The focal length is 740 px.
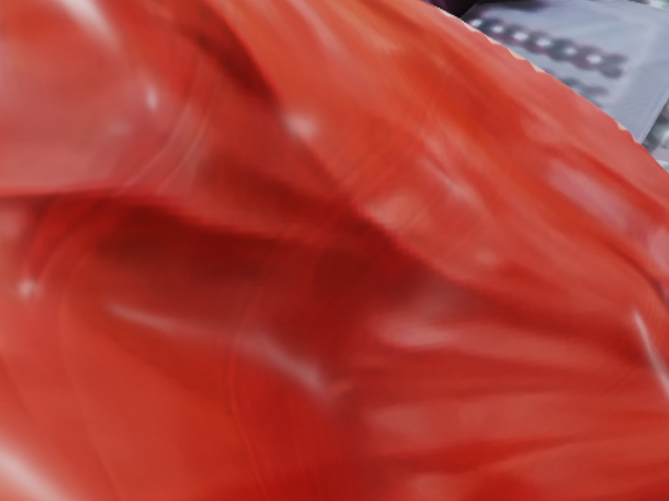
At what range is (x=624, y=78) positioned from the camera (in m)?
0.232

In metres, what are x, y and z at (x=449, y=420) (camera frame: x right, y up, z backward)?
(0.027, -0.040, -0.168)

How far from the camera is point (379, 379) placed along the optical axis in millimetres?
173

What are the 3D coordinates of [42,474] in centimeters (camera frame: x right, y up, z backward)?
(-4.2, -3.4, -11.9)

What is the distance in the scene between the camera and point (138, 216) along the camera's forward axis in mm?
143

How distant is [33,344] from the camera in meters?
0.137

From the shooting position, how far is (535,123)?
188 millimetres

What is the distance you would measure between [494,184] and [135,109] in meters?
0.078

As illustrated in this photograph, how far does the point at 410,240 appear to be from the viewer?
167 millimetres

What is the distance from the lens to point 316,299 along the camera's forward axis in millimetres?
170

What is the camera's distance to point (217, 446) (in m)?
0.145

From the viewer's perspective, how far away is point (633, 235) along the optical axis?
0.175 meters

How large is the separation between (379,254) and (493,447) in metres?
0.051

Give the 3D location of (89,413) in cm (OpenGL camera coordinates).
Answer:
(-3.9, -2.8, -13.1)
